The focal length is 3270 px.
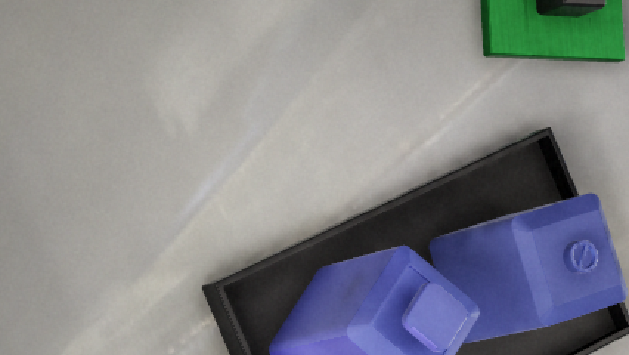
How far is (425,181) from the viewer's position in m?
1.332

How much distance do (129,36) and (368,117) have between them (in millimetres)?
108

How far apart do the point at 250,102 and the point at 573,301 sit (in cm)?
15.2

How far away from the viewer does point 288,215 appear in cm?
130.1

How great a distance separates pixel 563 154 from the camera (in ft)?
4.471

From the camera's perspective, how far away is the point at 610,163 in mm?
1373

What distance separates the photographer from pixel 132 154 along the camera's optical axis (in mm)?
1274

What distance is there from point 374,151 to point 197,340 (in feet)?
0.369

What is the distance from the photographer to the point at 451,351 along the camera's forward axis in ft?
4.067

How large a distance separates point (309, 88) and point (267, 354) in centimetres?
11.0

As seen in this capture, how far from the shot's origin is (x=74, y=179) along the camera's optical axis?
126.2 centimetres

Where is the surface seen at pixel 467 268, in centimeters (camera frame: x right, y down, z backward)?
(6.1, 3.6, -130.1)

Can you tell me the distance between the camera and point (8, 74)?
4.120 ft

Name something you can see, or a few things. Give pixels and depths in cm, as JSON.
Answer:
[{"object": "green rectangular board", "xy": [533, 8], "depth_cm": 135.8}]

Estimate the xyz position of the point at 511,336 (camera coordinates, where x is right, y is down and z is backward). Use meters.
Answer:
(0.081, 0.065, -1.335)
